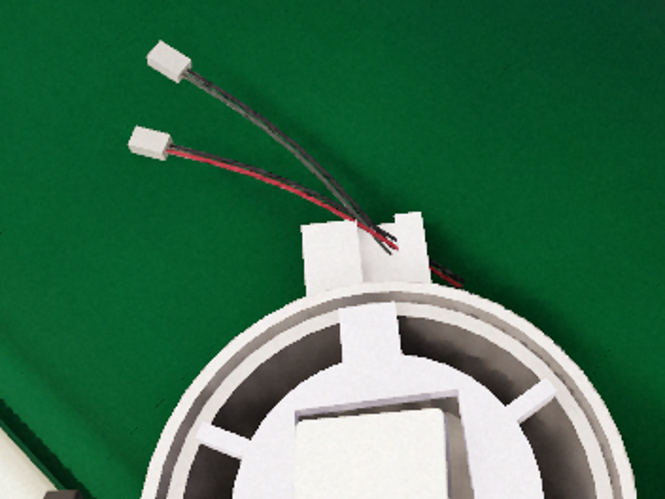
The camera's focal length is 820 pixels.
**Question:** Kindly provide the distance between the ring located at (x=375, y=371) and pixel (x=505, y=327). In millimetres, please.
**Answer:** 20 mm.

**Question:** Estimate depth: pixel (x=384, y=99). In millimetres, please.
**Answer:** 195 mm.

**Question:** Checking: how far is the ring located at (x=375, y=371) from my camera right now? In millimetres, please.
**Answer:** 106 mm.

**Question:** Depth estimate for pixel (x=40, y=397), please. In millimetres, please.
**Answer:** 170 mm.

